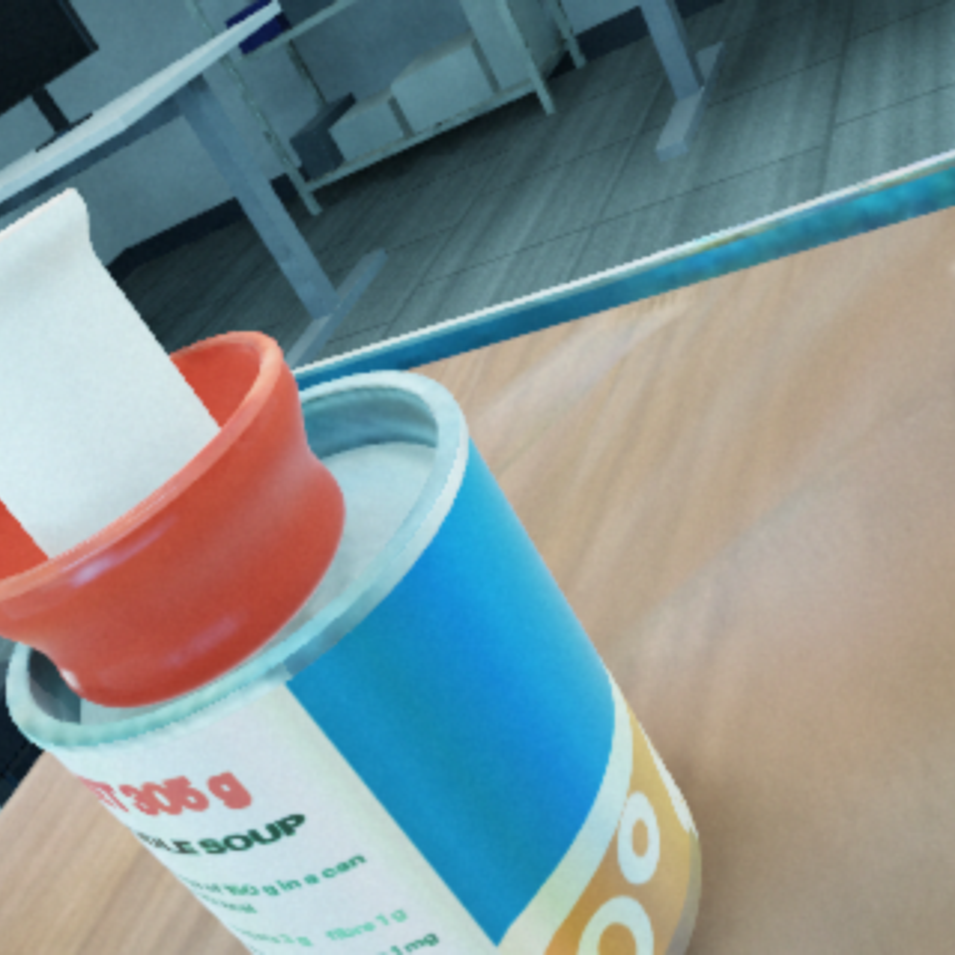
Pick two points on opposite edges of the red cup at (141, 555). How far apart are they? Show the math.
Real size: about 3.7 cm
Edge pixels: (22, 644), (305, 435)
Size in pixels = sqrt((305 - 22)^2 + (644 - 435)^2) = 352 px
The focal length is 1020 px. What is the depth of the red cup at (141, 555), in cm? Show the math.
Depth = focal length * real size / size in pixels = 1020 * 3.7 / 352 = 10.7 cm
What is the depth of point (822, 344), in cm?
23.3
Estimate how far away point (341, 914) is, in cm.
11.4
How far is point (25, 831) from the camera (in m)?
0.25
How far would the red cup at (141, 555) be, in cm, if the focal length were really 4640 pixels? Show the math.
Depth = focal length * real size / size in pixels = 4640 * 3.7 / 352 = 48.8 cm
